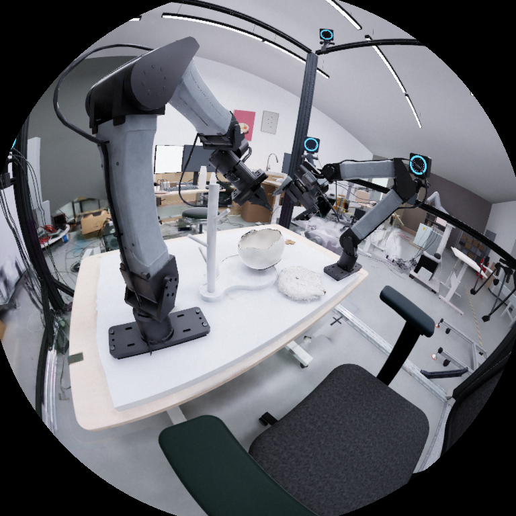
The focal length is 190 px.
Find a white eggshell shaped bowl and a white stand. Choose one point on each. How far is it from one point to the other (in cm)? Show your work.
White eggshell shaped bowl: at (261, 256), depth ~ 46.9 cm
White stand: at (236, 271), depth ~ 51.8 cm
Gap in the image plane ~ 7.8 cm
Depth gap = 51.8 - 46.9 = 4.9 cm
Total distance = sqrt(gap in the image plane**2 + depth gap**2) = sqrt(7.8**2 + 4.9**2) = 9.2 cm
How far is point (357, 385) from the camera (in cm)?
41.9
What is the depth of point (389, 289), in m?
0.463
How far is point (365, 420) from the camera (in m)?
0.309
